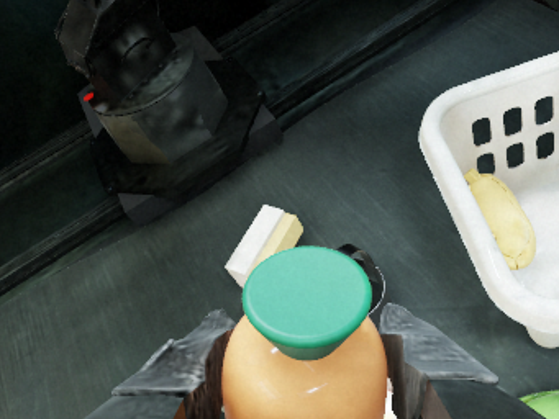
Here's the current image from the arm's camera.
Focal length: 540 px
(1) Is pixel (340,5) set back farther from the camera than pixel (120,360)?
Solution: Yep.
(2) the camera and pixel (41,40) less than 13 inches apart?
Solution: Nope.
(3) Depth ordering question: pixel (118,342) in front of pixel (523,115) relative to the camera?
Solution: Nope.
(4) What's the distance to pixel (205,185) from the camera position? I need it in inches. Just the number.
Solution: 23
(5) Can you estimate how far pixel (120,360) is from pixel (13,220)? I need it in inches. Just the number.
Solution: 11
(6) How far is pixel (13,220) from where the picture was taken? I need it in inches. Just the number.
Solution: 27
